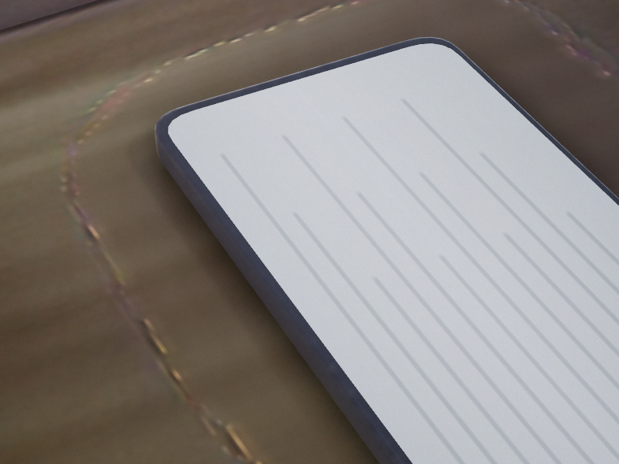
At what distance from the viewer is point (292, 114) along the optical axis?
384 millimetres

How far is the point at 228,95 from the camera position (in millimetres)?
391

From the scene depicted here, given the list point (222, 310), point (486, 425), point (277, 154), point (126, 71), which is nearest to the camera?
point (486, 425)

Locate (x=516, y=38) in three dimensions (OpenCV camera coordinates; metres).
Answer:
(0.049, -0.046, 0.423)

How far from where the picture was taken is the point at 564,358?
31.9 centimetres

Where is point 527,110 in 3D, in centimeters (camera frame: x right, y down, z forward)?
(4.9, -2.7, 39.8)

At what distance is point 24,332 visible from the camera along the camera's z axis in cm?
34.6

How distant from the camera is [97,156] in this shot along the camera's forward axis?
0.39m

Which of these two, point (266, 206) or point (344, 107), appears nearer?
point (266, 206)

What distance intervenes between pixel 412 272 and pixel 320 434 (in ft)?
0.13

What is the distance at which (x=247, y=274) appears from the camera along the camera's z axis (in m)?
0.35

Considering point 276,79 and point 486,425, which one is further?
point 276,79

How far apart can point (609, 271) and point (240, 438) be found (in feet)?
0.25

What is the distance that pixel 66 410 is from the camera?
1.075ft

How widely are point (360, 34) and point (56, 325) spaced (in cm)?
12.1

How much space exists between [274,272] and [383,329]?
2.7cm

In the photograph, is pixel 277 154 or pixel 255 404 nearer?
pixel 255 404

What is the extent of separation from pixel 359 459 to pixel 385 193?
0.07m

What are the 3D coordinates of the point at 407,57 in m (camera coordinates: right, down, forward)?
(0.022, -0.039, 0.400)

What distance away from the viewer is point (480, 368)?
1.042 feet

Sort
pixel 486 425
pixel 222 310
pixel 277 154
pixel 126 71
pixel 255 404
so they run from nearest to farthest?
1. pixel 486 425
2. pixel 255 404
3. pixel 222 310
4. pixel 277 154
5. pixel 126 71

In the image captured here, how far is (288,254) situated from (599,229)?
6.0cm

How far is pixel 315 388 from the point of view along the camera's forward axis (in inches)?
12.96
